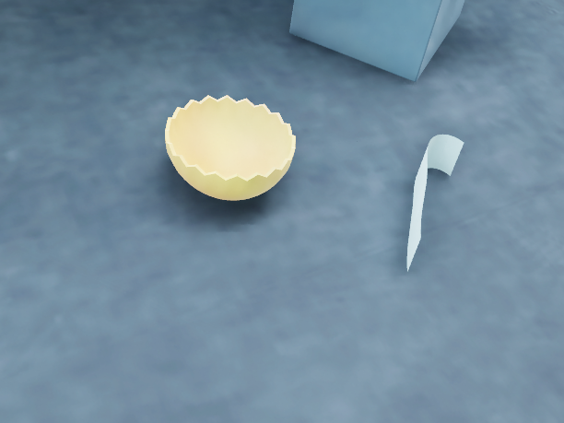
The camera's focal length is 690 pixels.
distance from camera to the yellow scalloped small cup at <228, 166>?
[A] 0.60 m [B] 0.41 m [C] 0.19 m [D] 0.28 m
[D]
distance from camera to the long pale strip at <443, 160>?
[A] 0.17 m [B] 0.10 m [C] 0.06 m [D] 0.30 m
[D]
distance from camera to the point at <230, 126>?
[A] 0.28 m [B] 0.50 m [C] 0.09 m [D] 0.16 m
[A]
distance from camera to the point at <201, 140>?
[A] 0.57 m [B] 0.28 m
[B]
